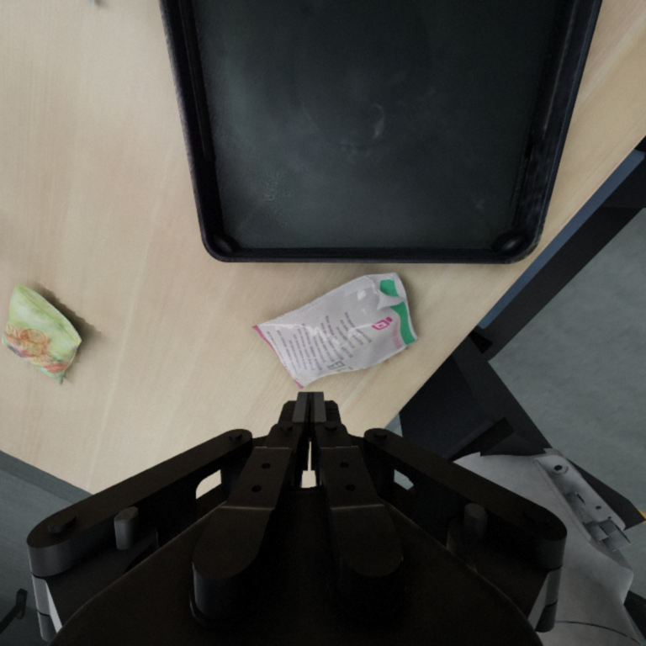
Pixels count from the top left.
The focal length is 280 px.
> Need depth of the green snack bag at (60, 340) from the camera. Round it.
14 in.
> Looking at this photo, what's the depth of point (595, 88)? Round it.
8 in.
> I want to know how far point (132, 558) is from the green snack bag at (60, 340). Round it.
16 in.
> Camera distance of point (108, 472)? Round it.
19 in.
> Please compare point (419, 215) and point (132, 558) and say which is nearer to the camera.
Point (132, 558).
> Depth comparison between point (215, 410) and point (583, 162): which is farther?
Point (215, 410).
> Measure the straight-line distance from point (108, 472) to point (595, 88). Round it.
30 in.
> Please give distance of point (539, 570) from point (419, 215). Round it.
10 in.
